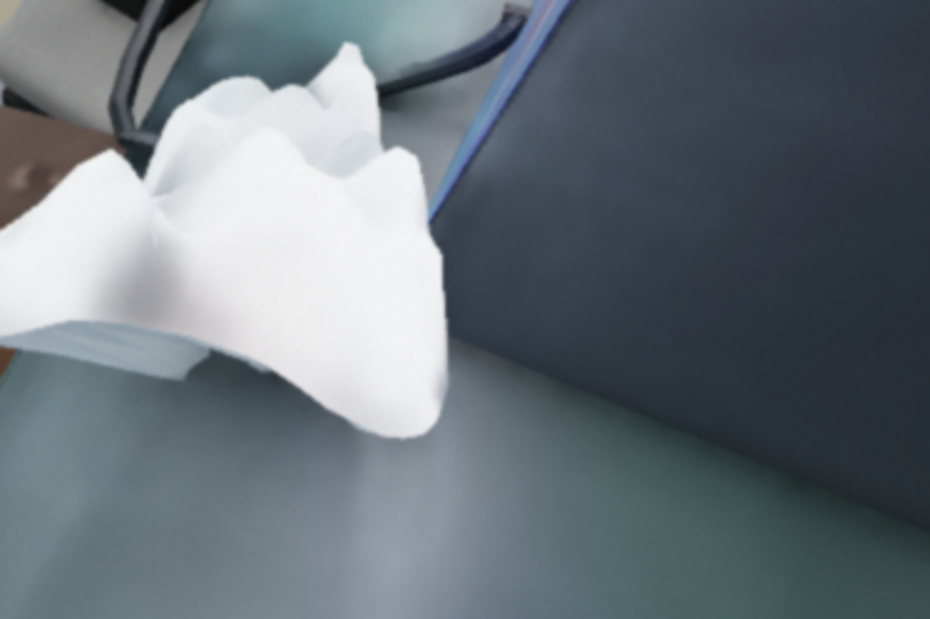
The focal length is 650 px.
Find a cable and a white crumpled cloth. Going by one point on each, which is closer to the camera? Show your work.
Cable: at (128, 128), depth ≈ 12.4 cm
White crumpled cloth: at (289, 192), depth ≈ 6.3 cm
Comparison: 6.3 < 12.4
Answer: white crumpled cloth
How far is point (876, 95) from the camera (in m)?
0.052
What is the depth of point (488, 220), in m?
0.084
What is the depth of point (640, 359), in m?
0.098
